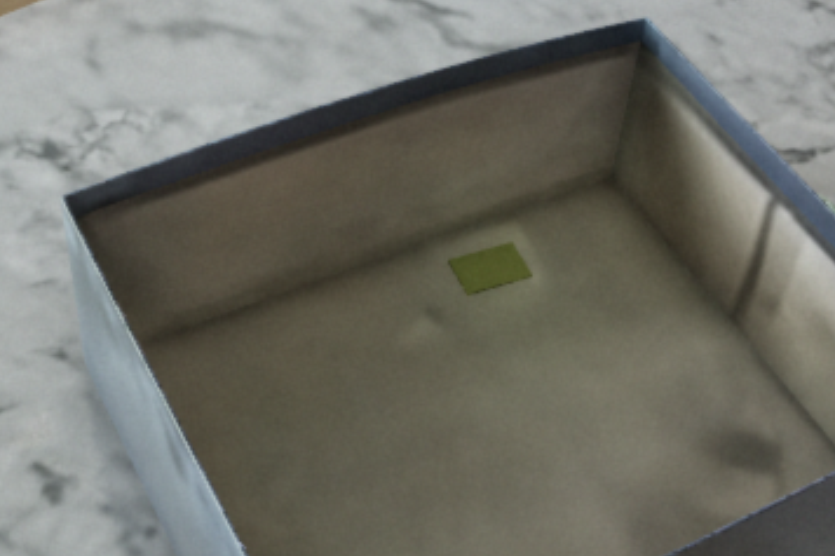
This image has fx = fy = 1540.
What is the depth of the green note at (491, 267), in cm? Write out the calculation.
Physical span ~ 3.7 cm
Edges: (457, 277), (522, 259)
Apparent span = sqrt((522 - 457)**2 + (277 - 259)**2) = 67 px
Distance from the camera = focal length * physical span / apparent span = 1540 * 3.7 / 67 = 85.0 cm
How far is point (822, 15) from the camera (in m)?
1.009
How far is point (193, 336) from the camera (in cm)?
75.4
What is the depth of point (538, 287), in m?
0.804
